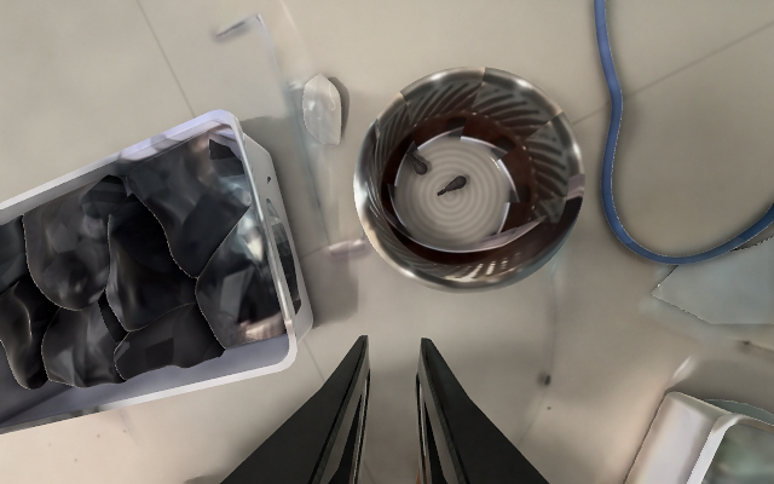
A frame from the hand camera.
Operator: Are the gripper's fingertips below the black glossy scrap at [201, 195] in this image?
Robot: Yes.
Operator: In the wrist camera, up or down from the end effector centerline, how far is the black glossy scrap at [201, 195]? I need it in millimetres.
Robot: Up 38 mm.
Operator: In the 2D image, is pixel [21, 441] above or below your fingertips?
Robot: Below.
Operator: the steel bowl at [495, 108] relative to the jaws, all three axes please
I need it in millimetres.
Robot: Right 83 mm / up 107 mm / forward 157 mm.
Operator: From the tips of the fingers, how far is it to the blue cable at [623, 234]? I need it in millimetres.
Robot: ~261 mm.
